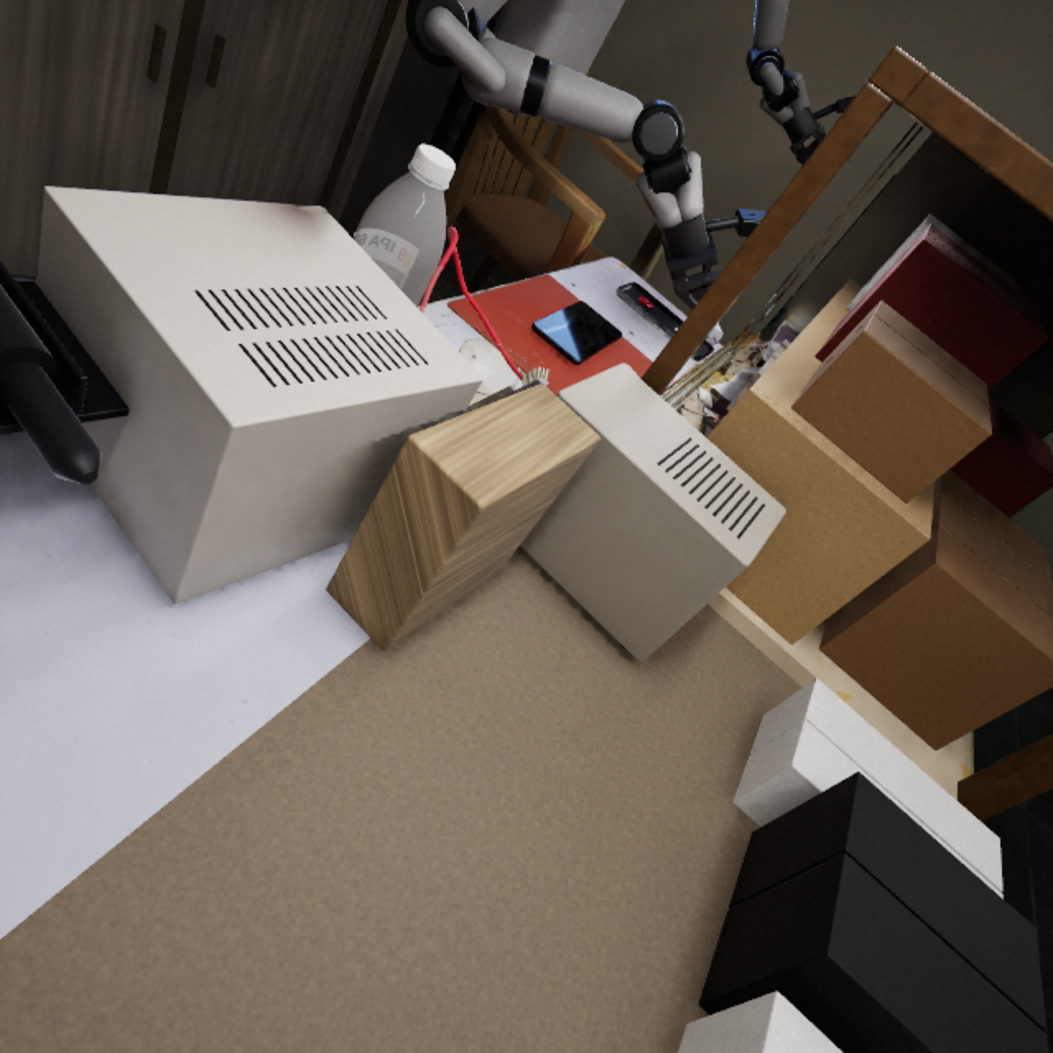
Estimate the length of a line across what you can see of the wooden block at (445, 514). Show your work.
Real span ≈ 20.9 cm
Edges: (359, 626), (545, 385)
Span in the image = √((545 − 359)² + (626 − 385)²) = 304 px
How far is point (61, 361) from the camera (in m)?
0.371
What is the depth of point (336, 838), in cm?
40.0
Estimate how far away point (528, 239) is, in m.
1.989
